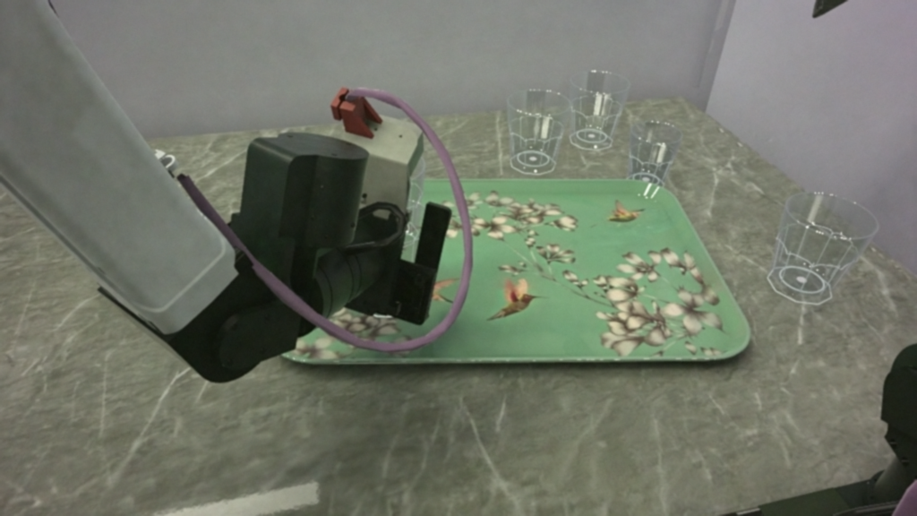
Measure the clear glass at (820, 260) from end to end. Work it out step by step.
Real size ≈ 11.4 cm
Opposite edges: (809, 303), (837, 195)
Size in pixels = sqrt((837 - 809)^2 + (303 - 195)^2) = 112 px
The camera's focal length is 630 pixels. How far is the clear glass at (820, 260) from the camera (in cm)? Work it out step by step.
Distance = focal length * real size / size in pixels = 630 * 11.4 / 112 = 64.1 cm
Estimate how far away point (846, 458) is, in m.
0.496
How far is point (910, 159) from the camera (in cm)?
73.1
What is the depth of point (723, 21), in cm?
100.1
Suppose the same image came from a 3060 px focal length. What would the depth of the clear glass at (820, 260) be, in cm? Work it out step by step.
Distance = focal length * real size / size in pixels = 3060 * 11.4 / 112 = 311.5 cm
